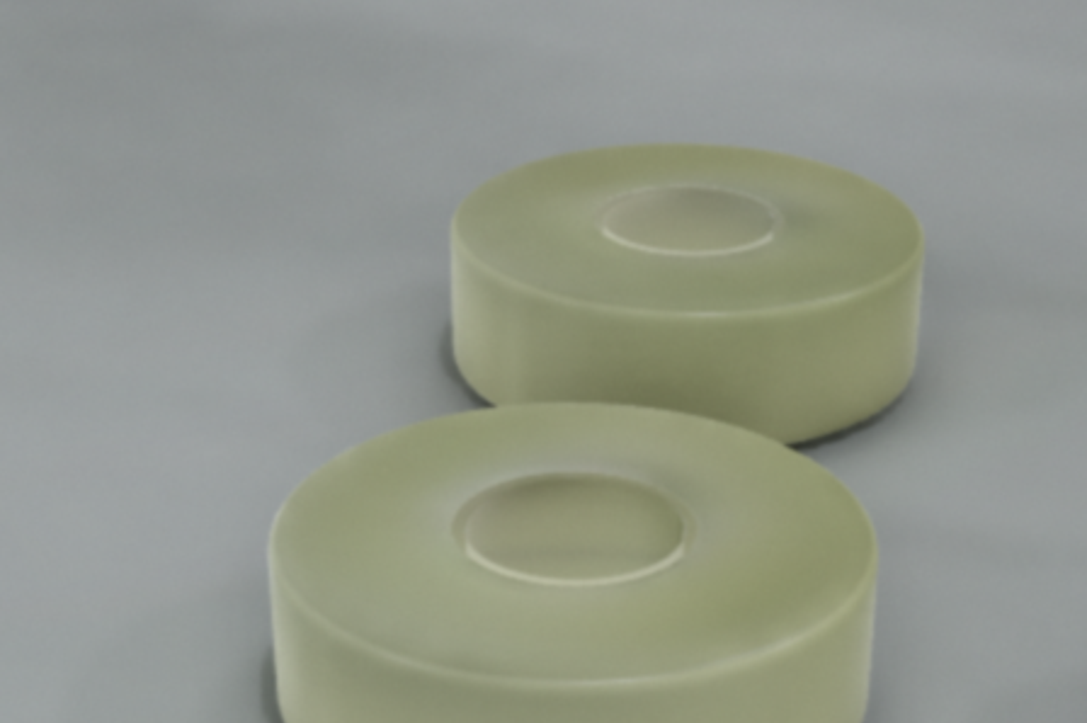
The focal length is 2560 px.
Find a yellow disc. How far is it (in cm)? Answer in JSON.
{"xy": [697, 248], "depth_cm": 33.3}
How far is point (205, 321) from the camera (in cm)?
33.7
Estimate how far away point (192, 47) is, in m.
0.435
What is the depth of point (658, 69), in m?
0.431
